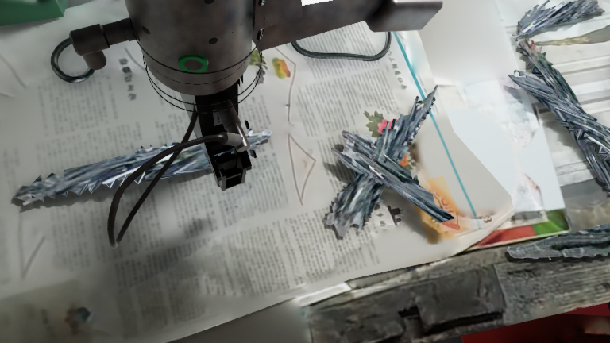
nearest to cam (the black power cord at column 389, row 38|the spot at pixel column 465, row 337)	The black power cord at column 389, row 38
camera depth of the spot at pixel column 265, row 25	22 centimeters
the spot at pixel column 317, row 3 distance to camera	23 centimeters
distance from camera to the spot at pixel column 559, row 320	72 centimeters
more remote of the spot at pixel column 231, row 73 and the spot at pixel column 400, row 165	The spot at pixel column 400, row 165
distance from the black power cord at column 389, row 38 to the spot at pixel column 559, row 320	54 centimeters
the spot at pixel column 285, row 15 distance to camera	22 centimeters
